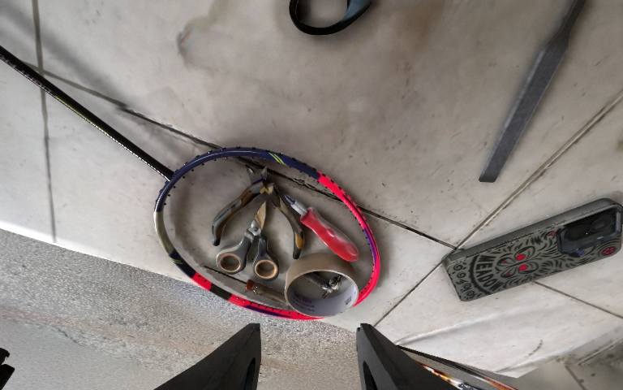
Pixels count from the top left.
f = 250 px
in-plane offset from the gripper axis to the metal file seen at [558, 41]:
Right 6.4 inches; up 5.6 inches.
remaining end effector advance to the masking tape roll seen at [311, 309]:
7.0 inches.
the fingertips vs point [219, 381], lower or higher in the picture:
Higher.
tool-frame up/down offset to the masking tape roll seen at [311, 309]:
Down 4.8 inches.
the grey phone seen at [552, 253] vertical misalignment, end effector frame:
Down 1.4 inches.
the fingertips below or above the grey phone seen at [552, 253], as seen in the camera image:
Below.
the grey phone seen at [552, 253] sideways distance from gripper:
Right 9.9 inches.
